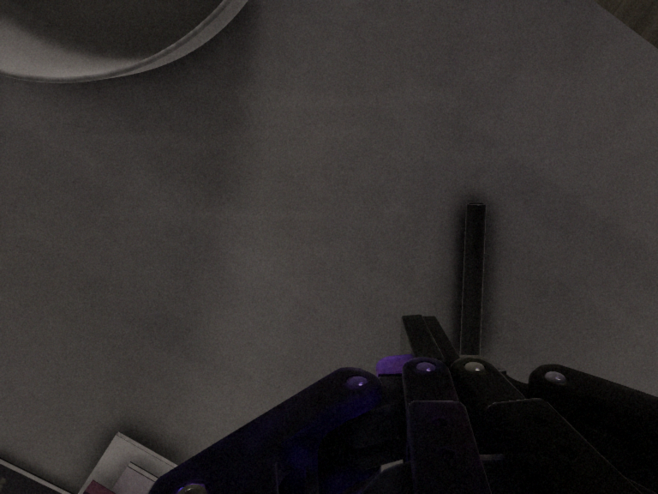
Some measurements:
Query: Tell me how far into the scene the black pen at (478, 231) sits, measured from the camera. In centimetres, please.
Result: 22.6 cm.
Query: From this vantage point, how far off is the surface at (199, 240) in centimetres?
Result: 24.0 cm.
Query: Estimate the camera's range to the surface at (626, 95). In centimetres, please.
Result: 22.0 cm.
